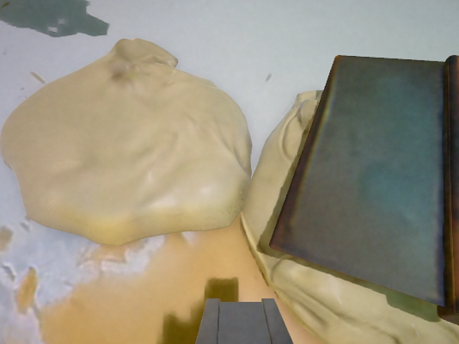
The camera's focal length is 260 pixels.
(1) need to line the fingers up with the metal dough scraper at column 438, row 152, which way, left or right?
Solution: right
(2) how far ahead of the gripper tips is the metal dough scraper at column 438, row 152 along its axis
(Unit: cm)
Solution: 9.2
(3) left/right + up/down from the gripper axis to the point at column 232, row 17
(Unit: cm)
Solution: 0.2 to the right, 23.8 up
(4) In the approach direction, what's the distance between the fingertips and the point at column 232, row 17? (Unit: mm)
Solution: 314
